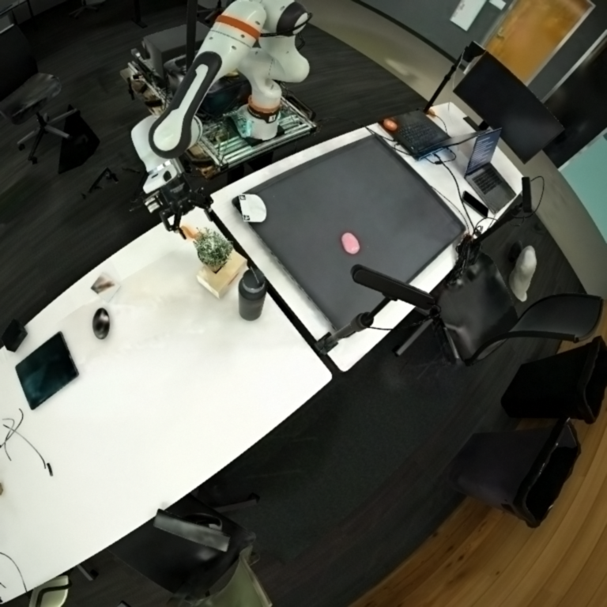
Is the distance from the camera to the potted plant at pixel x=213, y=247 smaller than the distance from the camera to the flat white paddle at pixel x=257, y=209?
=> Yes
What is the distance between the camera and the surface at x=461, y=201? Use a full sentence.
=> The range from the camera to the surface at x=461, y=201 is 1.27 m.
Under 0.9 m from the camera, the black laptop at pixel x=422, y=130?
=> No
How far from the camera would you say the tablet at pixel x=32, y=372 is? Use a full sentence.
=> Along the camera's viewing axis, the tablet at pixel x=32, y=372 is 0.69 m out.
How far away from the viewer does the black monitor at pixel x=517, y=121 sit? Use a full sentence.
=> Along the camera's viewing axis, the black monitor at pixel x=517, y=121 is 1.31 m out.
Is the surface at x=252, y=528 set back farther from the camera than the surface at x=110, y=304?
=> Yes
The black monitor at pixel x=517, y=121 is how far from the flat white paddle at pixel x=257, y=209? Use a full sentence.
=> distance from the flat white paddle at pixel x=257, y=209 to the black monitor at pixel x=517, y=121 is roughly 1.71 m
